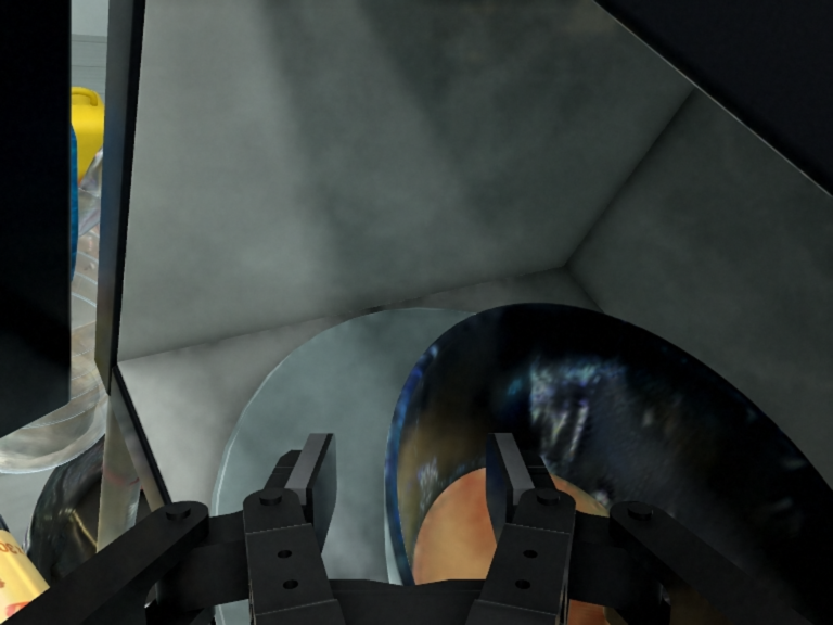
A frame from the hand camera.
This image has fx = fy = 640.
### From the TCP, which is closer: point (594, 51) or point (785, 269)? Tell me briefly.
Closest is point (594, 51).

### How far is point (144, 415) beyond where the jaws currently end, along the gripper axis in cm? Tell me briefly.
Still 5.8 cm.

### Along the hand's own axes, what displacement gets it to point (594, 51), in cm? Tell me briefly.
You'd move 7.4 cm right, 13.3 cm up and 10.7 cm forward.

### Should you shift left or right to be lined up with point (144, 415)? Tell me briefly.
Left, judging by the image.

